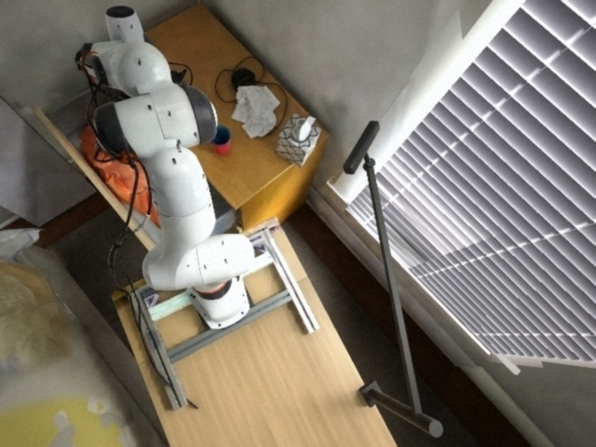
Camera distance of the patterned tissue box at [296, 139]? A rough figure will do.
I'd say 120 centimeters.
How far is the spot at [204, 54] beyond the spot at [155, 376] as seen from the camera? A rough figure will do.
Something like 32 centimeters.
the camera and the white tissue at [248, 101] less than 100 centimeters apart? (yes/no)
no
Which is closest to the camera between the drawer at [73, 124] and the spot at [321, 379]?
the spot at [321, 379]
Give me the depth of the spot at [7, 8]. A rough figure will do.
About 107 centimeters from the camera.
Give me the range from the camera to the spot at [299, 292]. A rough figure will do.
I'd say 116 centimeters.
